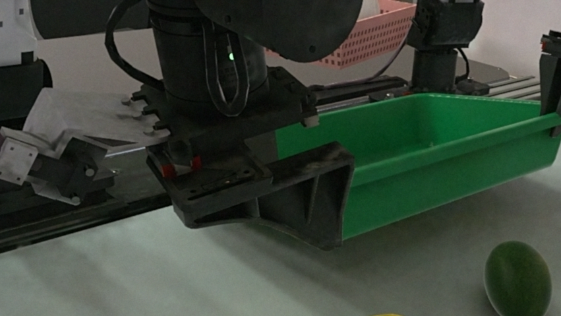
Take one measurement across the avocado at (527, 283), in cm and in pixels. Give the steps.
True size ~ 5.5 cm
Edge pixels: (484, 283), (552, 283)
Size in pixels = 552 - 484 = 68 px
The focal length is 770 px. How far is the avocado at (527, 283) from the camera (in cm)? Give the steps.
Distance from the camera = focal length * true size / size in pixels = 770 * 5.5 / 68 = 62.3 cm
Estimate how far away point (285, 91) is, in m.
0.439
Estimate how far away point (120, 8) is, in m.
0.363
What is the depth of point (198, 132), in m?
0.405
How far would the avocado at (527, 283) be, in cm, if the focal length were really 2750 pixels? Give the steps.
Distance from the camera = focal length * true size / size in pixels = 2750 * 5.5 / 68 = 222.4 cm
